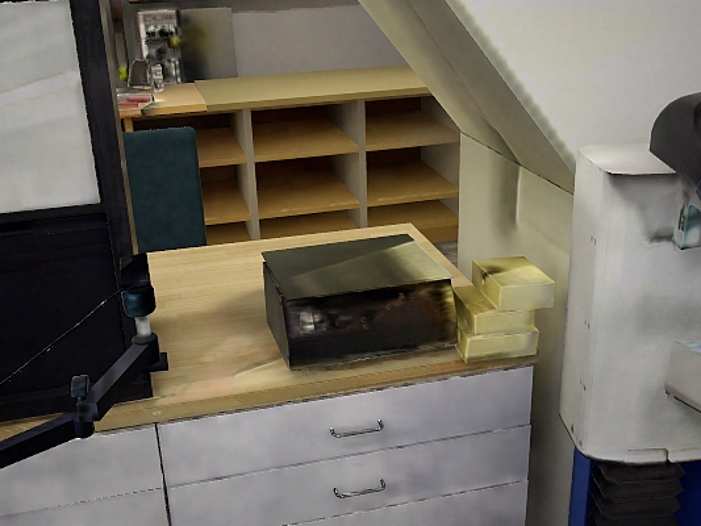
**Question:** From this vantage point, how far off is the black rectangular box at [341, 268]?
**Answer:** Approx. 1.65 metres

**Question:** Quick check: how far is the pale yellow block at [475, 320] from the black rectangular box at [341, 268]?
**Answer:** Approx. 0.29 metres

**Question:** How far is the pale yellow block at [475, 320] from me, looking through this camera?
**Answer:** Approx. 1.60 metres

